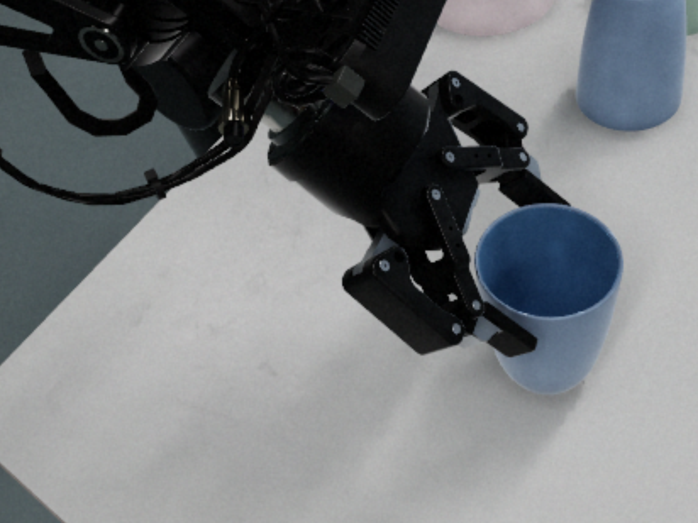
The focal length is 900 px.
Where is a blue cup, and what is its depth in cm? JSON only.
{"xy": [614, 53], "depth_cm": 62.0}
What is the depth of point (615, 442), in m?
0.52
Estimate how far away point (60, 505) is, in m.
0.56
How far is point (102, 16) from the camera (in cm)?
38.2
